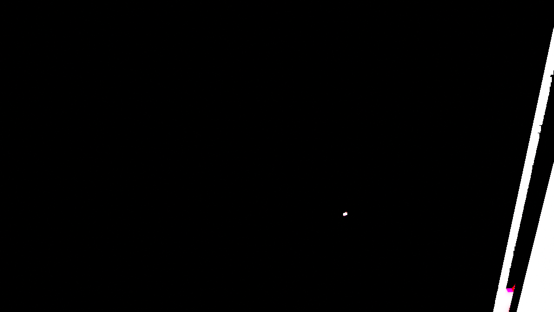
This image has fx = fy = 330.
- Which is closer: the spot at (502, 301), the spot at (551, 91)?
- The spot at (551, 91).
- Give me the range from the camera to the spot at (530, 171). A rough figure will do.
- 147 centimetres.
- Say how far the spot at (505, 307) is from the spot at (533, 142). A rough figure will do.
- 94 centimetres.
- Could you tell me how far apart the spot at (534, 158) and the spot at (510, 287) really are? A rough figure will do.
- 73 centimetres.
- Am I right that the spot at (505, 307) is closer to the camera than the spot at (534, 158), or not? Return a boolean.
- False
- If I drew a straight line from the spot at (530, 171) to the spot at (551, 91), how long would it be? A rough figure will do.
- 36 centimetres.
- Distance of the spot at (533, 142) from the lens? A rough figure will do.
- 143 centimetres.
